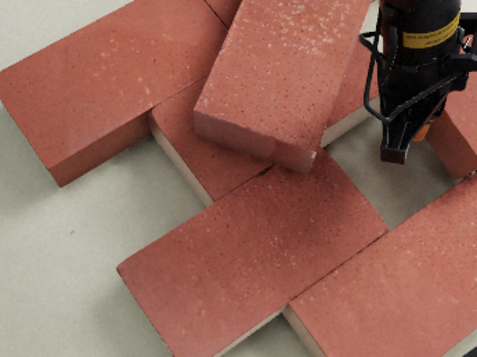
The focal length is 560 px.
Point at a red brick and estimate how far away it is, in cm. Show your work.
Position in the image: (278, 42)
Edge pixels: (228, 31), (345, 74)
Size in pixels = √((345 - 228)² + (74 - 31)²) = 125 px
True size ≈ 12.0 cm
Distance from the camera = focal length × true size / size in pixels = 560 × 12.0 / 125 = 53.8 cm
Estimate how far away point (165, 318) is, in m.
0.495
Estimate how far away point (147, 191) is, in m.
0.585
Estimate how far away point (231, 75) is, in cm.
52.1
